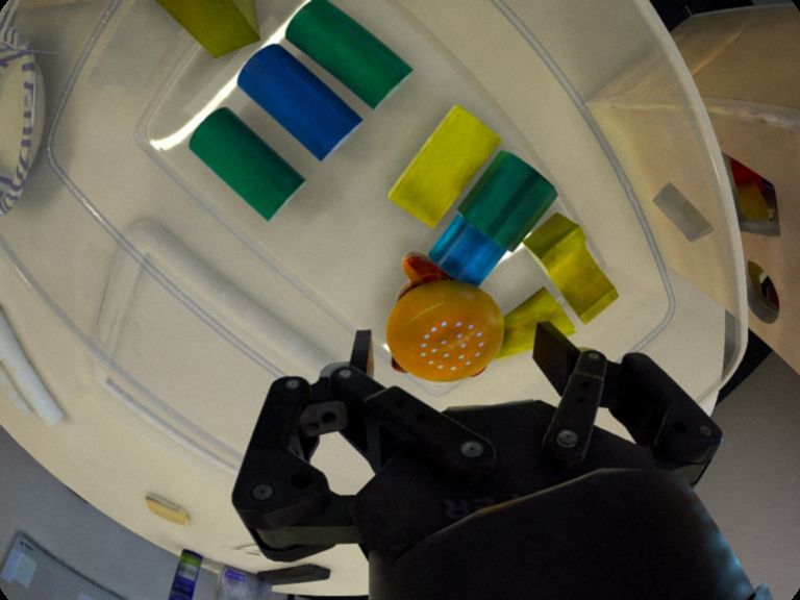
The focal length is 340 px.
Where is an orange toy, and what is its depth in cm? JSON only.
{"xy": [431, 349], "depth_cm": 18.9}
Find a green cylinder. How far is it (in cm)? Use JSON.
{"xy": [215, 144], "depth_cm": 13.2}
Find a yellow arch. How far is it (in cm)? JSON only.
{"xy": [576, 289], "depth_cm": 18.8}
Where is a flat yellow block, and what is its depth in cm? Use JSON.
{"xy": [421, 190], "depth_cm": 16.3}
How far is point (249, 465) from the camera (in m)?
0.074
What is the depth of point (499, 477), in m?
0.072
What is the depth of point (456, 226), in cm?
17.8
